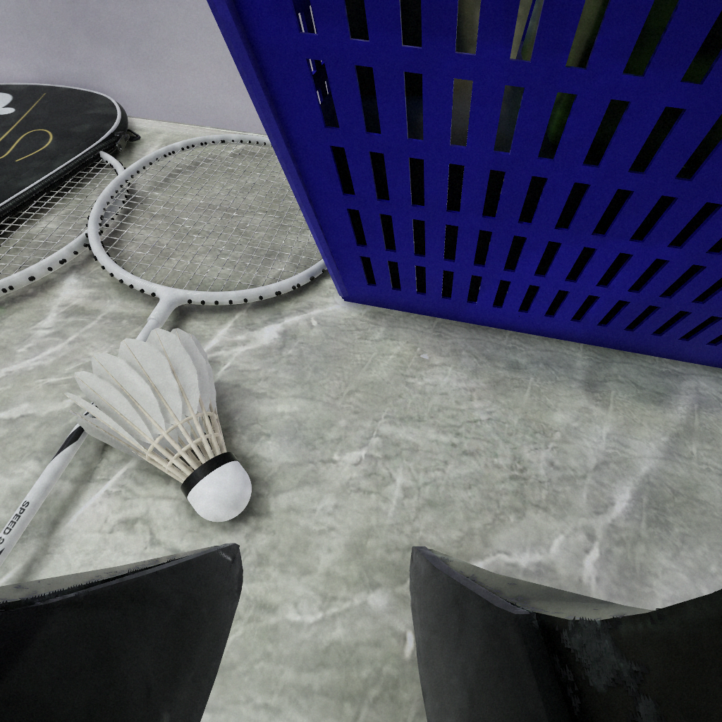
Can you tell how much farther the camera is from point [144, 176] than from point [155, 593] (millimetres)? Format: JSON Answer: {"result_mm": 328}
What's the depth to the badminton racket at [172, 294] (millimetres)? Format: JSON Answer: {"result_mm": 263}
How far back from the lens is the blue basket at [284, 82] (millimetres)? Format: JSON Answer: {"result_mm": 167}
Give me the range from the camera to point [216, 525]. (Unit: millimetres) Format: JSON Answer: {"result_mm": 190}
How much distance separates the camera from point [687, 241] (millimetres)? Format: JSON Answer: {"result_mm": 194}
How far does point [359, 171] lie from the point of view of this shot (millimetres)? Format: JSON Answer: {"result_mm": 197}
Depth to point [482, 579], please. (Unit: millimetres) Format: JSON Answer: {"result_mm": 58}
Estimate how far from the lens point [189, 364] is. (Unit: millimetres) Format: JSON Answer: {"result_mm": 192}
